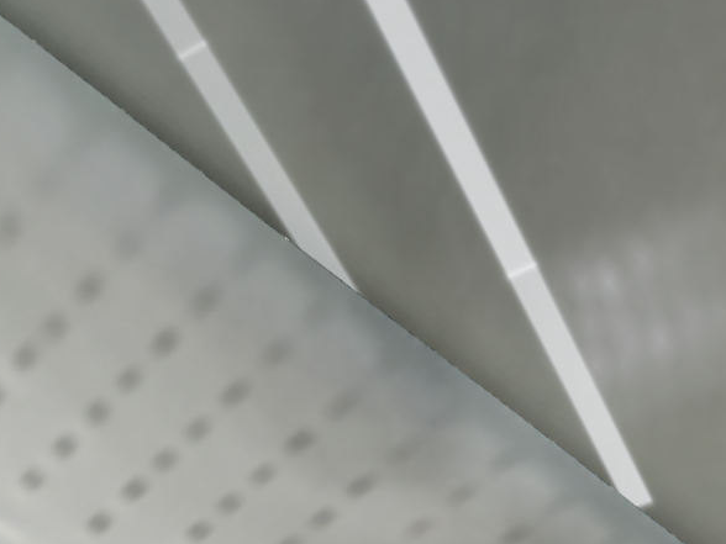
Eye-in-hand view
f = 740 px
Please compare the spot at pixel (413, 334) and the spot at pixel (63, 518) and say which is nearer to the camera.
spot at pixel (413, 334)

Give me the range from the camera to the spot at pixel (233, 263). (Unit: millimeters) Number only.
120

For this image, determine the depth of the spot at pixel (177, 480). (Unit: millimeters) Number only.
141

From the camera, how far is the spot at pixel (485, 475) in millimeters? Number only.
134

